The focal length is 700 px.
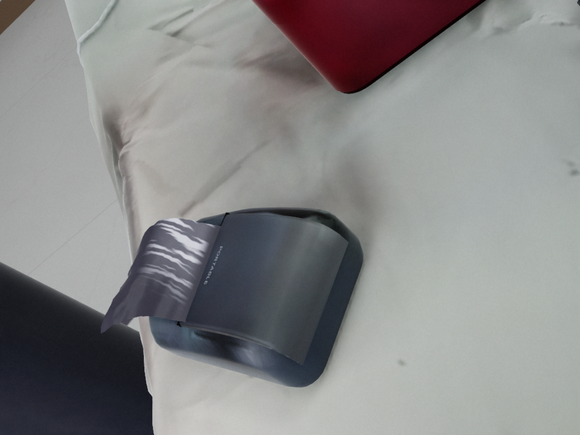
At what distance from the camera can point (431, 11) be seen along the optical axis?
1.432 ft

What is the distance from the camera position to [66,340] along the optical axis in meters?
0.624

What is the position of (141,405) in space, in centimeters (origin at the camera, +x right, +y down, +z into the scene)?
(-14.4, 18.2, 67.4)

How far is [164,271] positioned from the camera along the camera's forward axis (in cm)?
39.5

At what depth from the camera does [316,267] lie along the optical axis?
1.186 ft

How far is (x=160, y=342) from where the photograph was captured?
419mm

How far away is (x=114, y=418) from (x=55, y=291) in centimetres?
13.3

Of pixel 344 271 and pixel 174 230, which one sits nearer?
pixel 344 271

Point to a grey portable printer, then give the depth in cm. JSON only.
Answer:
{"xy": [237, 274], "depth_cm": 37.4}

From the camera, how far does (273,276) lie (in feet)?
1.179

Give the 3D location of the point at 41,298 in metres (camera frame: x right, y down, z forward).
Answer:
(-0.224, 0.073, 0.627)

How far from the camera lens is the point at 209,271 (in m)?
0.390

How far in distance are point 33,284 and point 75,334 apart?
60mm

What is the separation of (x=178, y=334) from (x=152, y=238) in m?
0.058

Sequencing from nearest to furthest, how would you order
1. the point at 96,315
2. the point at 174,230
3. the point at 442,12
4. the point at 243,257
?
the point at 243,257 < the point at 174,230 < the point at 442,12 < the point at 96,315

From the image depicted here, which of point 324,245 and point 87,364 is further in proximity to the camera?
point 87,364

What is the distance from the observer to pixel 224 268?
383 millimetres
